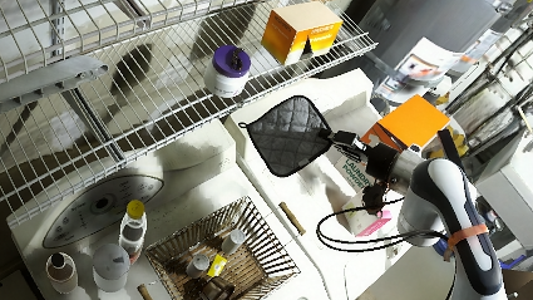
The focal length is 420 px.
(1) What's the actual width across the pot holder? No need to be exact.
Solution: 17 cm
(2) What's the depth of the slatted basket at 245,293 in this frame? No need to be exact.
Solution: 106 cm
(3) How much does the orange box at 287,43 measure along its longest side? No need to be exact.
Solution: 23 cm
